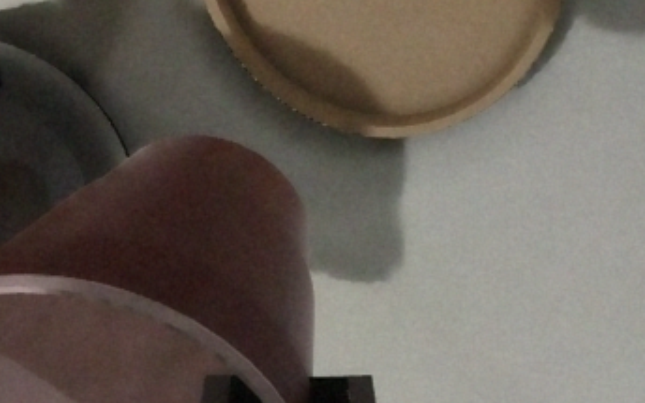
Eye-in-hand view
How far away does pixel (158,102) sit from the point where this was shot? No need to be exact.

roughly 43 cm

Pixel (265,267) from pixel (184,370), distance? No need to be exact.

roughly 7 cm

Estimate the camera's range to pixel (587,115). No need to be exact.

roughly 41 cm

How far is it from pixel (122,379) over to pixel (77,177)? No need to be exact.

roughly 17 cm

Estimate, in the real 3D scene, the distance from pixel (435,229) to pixel (158,102). No need to be exact.

roughly 15 cm

